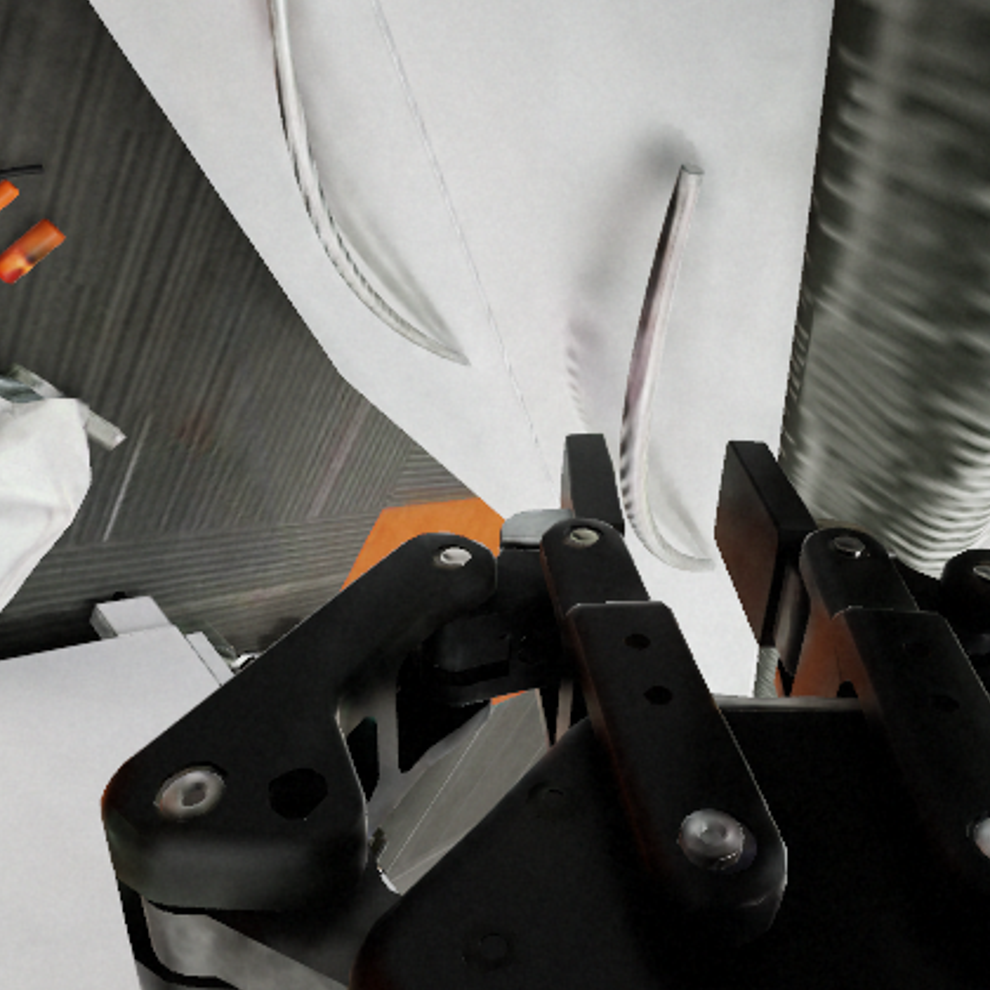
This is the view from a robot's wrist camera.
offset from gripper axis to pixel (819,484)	right: 54 mm and down: 31 mm
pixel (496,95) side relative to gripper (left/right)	left
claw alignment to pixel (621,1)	left: 7 mm and up: 82 mm
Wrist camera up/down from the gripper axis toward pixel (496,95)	up
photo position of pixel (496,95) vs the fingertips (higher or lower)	higher
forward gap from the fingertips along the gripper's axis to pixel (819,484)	58 mm
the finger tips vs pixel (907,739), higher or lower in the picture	higher
